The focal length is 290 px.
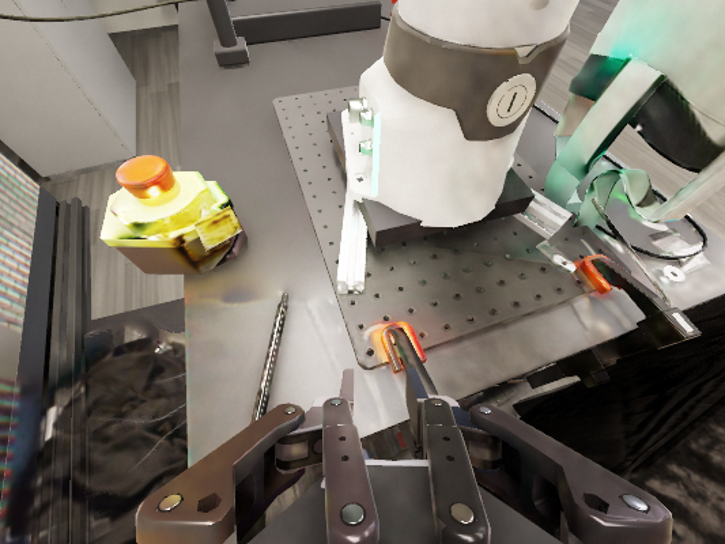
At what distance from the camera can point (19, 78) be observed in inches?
47.11

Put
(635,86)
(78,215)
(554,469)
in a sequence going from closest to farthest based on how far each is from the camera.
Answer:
1. (554,469)
2. (635,86)
3. (78,215)

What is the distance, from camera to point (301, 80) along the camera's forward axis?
21.59 inches

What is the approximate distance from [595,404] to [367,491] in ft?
1.13

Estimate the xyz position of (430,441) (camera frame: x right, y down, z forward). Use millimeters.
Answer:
(21, 54, 93)

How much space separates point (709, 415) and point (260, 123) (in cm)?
57.8

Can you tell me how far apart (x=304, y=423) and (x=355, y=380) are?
0.14m

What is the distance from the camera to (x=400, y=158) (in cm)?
24.3

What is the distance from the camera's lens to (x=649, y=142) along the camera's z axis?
24.1cm

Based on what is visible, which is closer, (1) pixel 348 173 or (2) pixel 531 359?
(2) pixel 531 359

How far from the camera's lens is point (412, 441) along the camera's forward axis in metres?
0.28

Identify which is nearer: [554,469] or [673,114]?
[554,469]

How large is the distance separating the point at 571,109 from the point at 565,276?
0.19 metres

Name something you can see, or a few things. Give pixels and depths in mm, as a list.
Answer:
- emergency stop button (144,221): 248 mm
- pen (276,333): 267 mm

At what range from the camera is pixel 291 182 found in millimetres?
394

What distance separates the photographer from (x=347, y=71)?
57.1 centimetres

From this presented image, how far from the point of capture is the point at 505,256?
12.48 inches

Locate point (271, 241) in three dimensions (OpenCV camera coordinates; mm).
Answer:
(-108, -36, 339)
